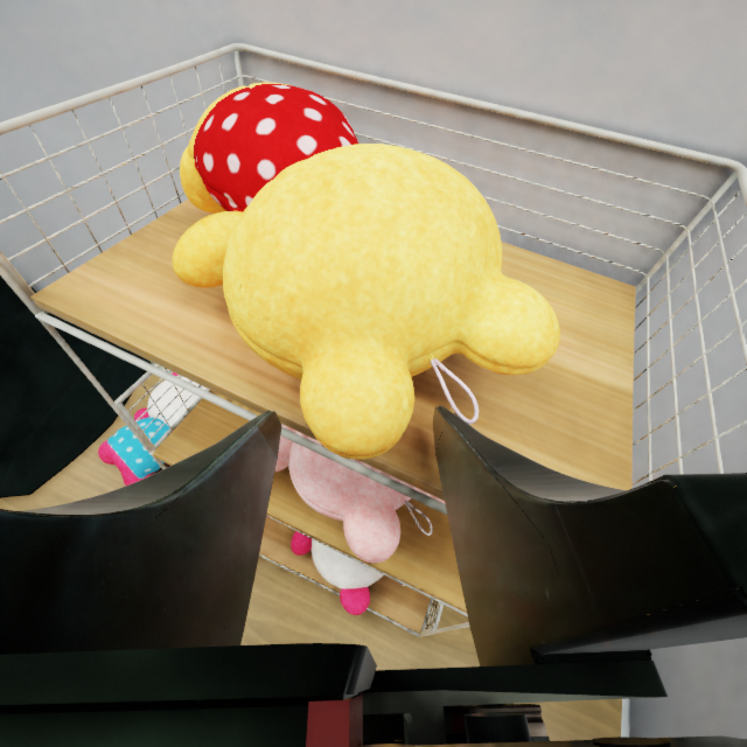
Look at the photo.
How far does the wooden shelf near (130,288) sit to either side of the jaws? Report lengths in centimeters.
11.6 cm left
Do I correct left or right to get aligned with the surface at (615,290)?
right
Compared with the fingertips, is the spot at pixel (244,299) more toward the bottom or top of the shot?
top
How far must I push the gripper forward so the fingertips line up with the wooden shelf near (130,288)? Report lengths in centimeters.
8.0 cm
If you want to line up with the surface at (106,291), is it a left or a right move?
left
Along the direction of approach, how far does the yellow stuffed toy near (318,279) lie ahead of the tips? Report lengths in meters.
0.010 m
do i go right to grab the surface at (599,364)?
yes
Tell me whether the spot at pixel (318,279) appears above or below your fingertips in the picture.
above
